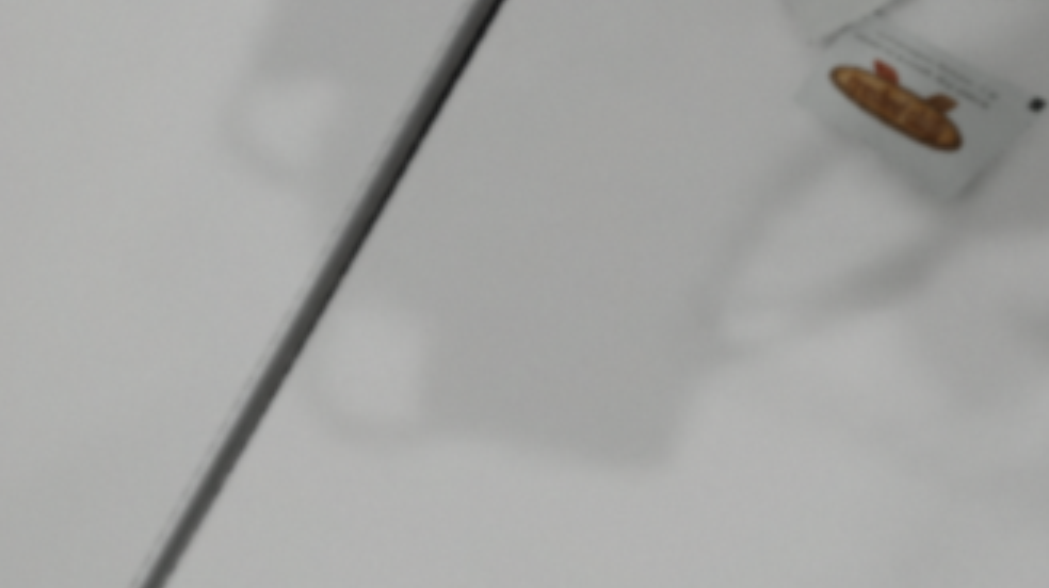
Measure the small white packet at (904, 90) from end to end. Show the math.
Real span ≈ 5.8 cm
Edges: (834, 43), (997, 152)
Apparent span = √((997 - 834)² + (152 - 43)²) = 196 px
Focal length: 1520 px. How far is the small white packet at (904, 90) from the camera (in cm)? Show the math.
Distance from the camera = focal length · real span / apparent span = 1520 · 5.8 / 196 = 45.0 cm
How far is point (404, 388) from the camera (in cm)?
43.9
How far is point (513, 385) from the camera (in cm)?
43.3
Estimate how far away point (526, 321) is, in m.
0.44
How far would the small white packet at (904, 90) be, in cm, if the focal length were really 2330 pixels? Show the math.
Distance from the camera = focal length · real span / apparent span = 2330 · 5.8 / 196 = 68.9 cm
